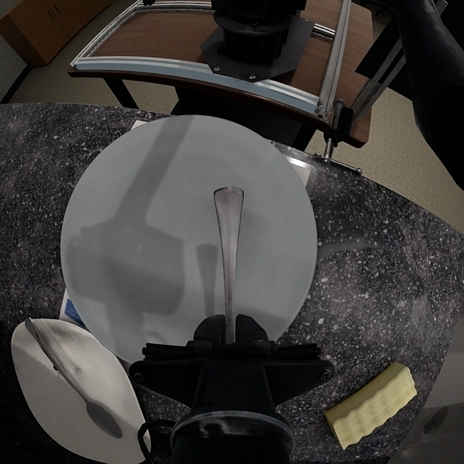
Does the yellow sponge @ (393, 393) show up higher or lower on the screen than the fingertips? Lower.
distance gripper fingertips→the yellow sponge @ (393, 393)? 20.9 centimeters.
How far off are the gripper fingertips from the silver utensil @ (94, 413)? 22.4 centimeters.
